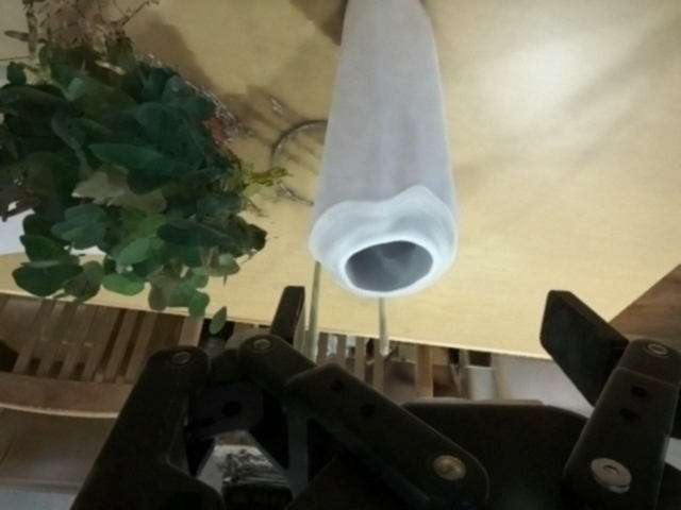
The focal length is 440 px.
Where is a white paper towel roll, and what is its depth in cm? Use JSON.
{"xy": [405, 191], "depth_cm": 19.7}
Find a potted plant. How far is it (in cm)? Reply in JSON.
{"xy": [119, 141], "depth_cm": 25.1}
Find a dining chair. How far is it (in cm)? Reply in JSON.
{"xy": [109, 403], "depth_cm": 90.0}
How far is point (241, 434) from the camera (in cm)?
193.9
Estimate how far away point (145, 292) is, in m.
0.740
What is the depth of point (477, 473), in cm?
6.8
